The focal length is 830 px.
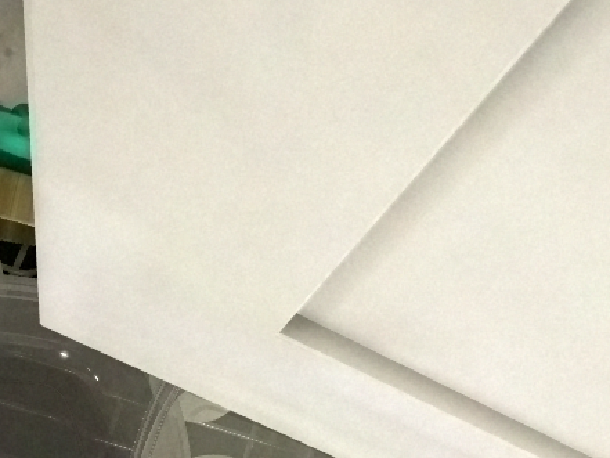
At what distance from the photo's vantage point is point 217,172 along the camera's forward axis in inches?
5.57

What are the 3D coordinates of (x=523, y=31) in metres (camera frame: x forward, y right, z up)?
(0.090, 0.024, 0.021)

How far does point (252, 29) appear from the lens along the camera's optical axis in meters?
0.108

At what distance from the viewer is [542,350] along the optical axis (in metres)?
0.164

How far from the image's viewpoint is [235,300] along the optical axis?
18.6 centimetres

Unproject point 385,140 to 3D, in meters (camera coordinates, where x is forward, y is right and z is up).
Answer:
(0.116, 0.011, 0.012)

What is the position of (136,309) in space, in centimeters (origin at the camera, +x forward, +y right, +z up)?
(21.6, -4.2, -2.1)

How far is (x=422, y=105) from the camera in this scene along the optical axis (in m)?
0.107

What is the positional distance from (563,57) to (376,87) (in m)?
0.023

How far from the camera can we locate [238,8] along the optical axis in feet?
0.348

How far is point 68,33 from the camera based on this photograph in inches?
4.94

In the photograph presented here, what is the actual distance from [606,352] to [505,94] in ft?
0.228

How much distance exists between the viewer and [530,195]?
0.124 metres

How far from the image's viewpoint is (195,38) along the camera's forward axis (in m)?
0.114
